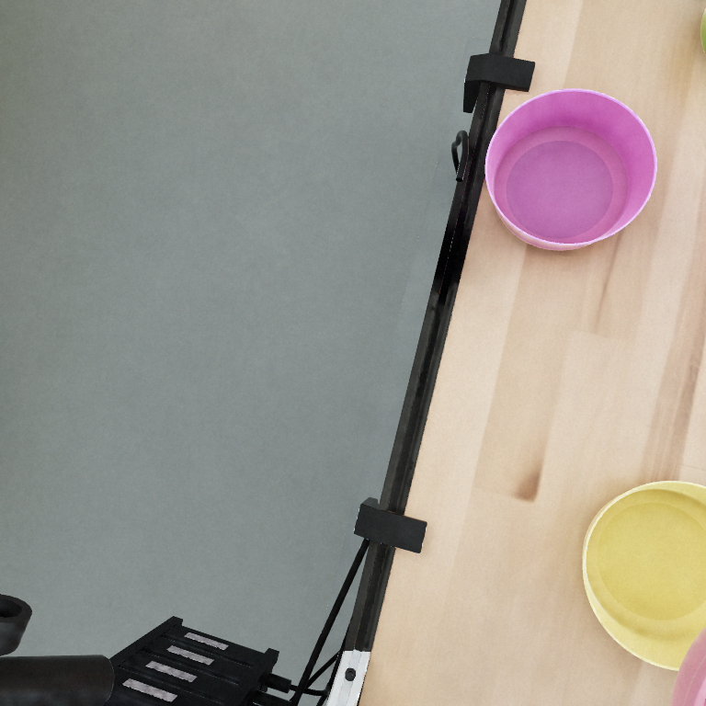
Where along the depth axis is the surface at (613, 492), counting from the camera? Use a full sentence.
The surface at (613, 492) has a depth from the camera of 44.3 centimeters.

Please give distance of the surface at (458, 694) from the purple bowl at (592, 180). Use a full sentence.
As the crow flies, the surface at (458, 694) to the purple bowl at (592, 180) is 39.9 centimeters.

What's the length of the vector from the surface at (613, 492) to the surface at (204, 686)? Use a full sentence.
The surface at (204, 686) lies at a distance from the surface at (613, 492) of about 37.8 centimeters.

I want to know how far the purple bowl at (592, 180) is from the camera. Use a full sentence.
The camera sees the purple bowl at (592, 180) at a depth of 47.2 centimeters.

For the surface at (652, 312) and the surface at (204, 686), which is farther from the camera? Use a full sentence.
Checking the surface at (652, 312) against the surface at (204, 686), the farther from the camera turns out to be the surface at (204, 686).

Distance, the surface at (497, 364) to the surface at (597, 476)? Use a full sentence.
The distance of the surface at (497, 364) from the surface at (597, 476) is about 10.9 centimeters.

